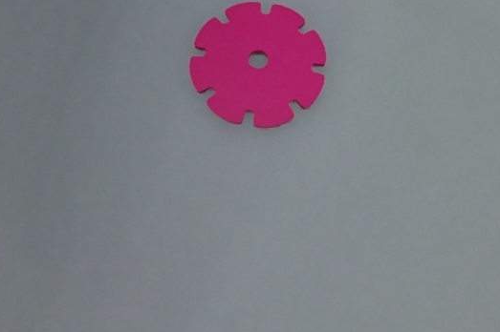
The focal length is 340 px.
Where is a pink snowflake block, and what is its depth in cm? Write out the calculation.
Location: (228, 71)
Edge pixels: (203, 56), (321, 73)
Size in the image = √((321 - 203)² + (73 - 56)²) = 119 px
Physical size ≈ 2.9 cm
Distance = focal length · physical size / size in the image = 340 · 2.9 / 119 = 8.3 cm
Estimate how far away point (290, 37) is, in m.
0.08
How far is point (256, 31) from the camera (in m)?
0.08
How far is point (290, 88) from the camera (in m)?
0.08
